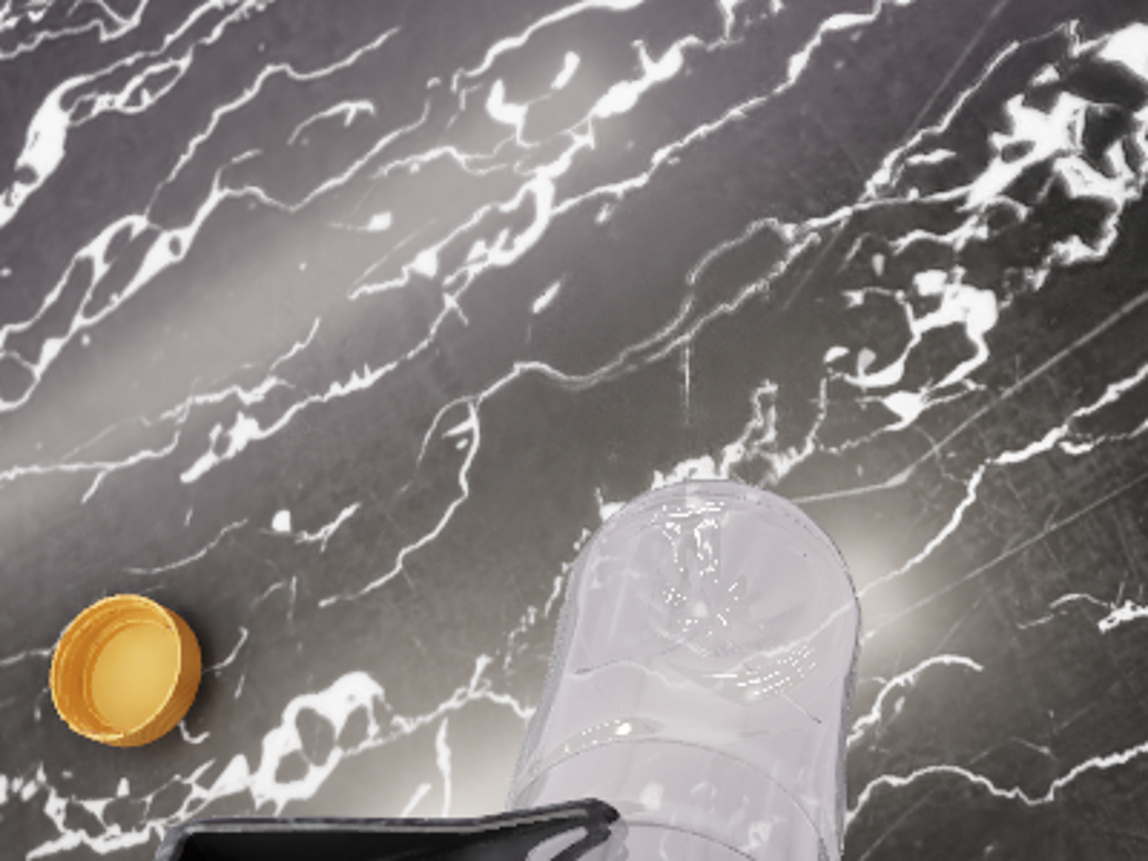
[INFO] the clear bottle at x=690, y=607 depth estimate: 44.6 cm
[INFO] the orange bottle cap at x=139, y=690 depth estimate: 63.8 cm
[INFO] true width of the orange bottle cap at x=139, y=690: 4.3 cm
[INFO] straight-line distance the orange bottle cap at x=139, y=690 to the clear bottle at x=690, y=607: 25.0 cm
